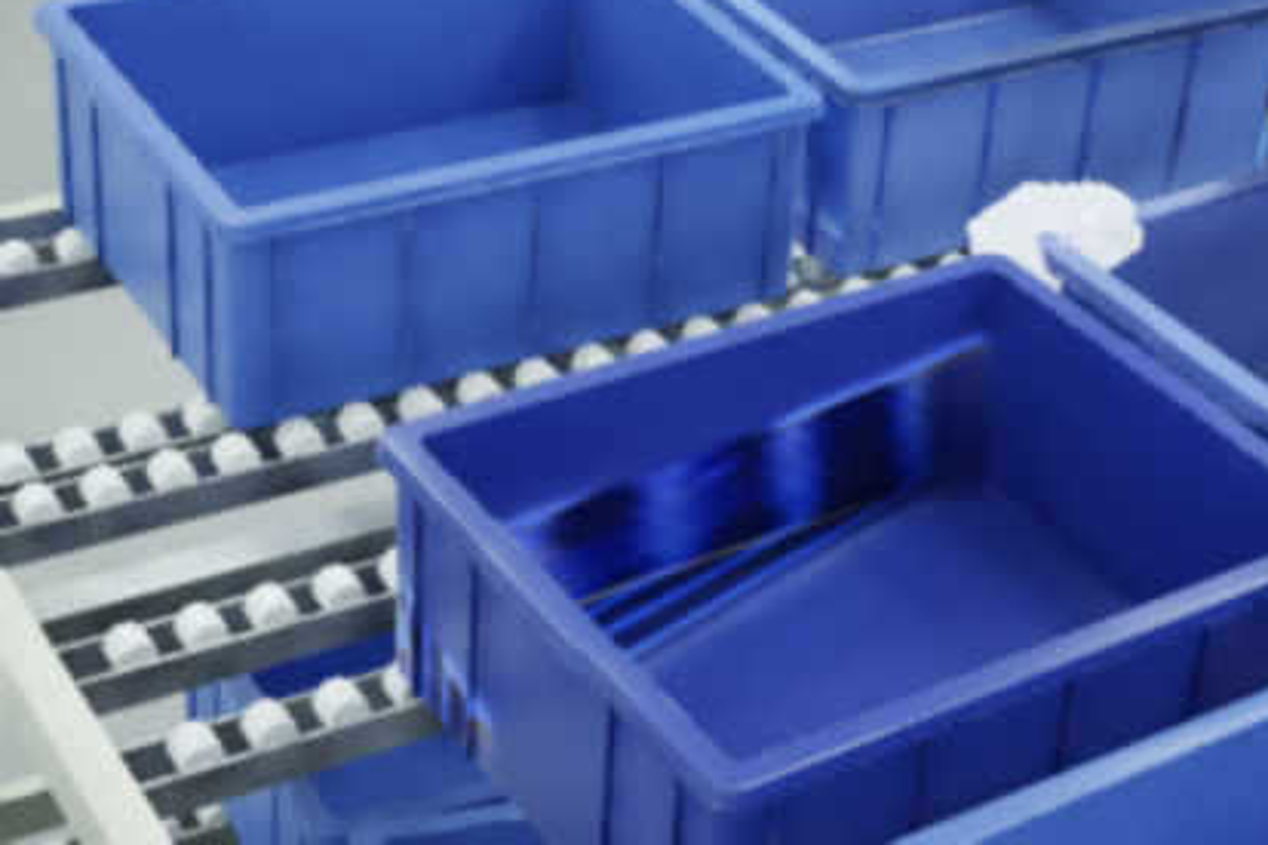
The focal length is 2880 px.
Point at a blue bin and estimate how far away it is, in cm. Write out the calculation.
Location: (244, 201)
Edges: (73, 227), (822, 102)
Apparent span = √((822 − 73)² + (227 − 102)²) = 759 px
Physical span ≈ 55.3 cm
Depth = focal length × physical span ÷ apparent span = 2880 × 55.3 ÷ 759 = 209.8 cm
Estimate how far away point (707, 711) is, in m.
1.723
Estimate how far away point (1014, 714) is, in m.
1.534
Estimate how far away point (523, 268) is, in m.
2.007
